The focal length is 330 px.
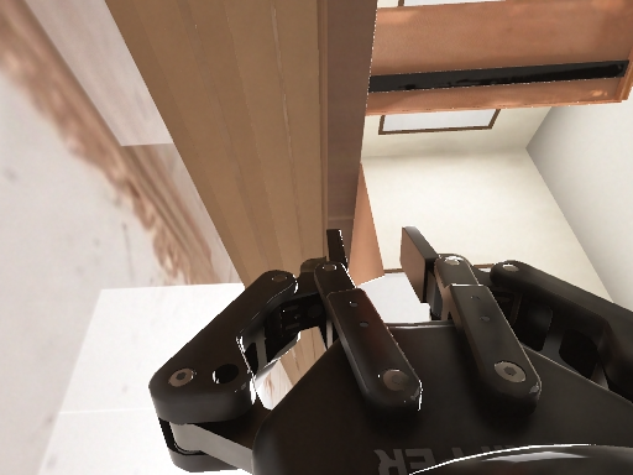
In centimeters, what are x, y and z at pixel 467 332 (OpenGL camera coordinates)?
(3.8, -2.3, -8.3)

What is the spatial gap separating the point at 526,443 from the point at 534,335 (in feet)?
0.220

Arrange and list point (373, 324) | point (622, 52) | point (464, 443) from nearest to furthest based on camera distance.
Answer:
point (464, 443) → point (373, 324) → point (622, 52)

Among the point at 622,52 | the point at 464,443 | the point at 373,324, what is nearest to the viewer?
the point at 464,443

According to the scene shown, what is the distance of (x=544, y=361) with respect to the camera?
0.082 metres

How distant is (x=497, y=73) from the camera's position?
64.1cm

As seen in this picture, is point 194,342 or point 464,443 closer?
point 464,443

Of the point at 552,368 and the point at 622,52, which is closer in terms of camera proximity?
the point at 552,368

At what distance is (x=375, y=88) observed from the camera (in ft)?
2.129

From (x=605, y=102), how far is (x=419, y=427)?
2.906 ft

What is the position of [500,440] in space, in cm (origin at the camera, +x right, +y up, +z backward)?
(3.5, -3.9, -6.4)

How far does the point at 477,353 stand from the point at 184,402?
66 mm

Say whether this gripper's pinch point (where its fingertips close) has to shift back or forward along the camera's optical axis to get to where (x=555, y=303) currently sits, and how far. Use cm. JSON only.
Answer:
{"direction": "back", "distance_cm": 6.8}

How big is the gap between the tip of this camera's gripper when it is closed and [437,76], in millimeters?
600

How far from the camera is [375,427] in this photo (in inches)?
2.65

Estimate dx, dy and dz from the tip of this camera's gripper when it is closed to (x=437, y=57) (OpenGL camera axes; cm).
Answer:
(20.1, 34.5, -46.4)

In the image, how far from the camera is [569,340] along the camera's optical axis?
105mm

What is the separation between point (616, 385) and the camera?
82mm

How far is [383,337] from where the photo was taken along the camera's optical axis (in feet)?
0.270

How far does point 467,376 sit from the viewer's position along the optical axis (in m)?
0.078

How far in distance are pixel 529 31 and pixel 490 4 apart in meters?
0.093

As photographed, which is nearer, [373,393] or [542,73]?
[373,393]

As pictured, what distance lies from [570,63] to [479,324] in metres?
0.789

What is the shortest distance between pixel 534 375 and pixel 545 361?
0.64 inches

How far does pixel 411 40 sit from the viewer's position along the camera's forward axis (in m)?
0.621

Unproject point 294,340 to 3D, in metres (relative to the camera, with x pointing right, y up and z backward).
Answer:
(-0.008, -0.038, -0.123)

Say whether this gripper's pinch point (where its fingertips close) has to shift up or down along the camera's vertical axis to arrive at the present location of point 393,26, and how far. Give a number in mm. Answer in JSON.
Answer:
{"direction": "up", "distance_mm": 388}
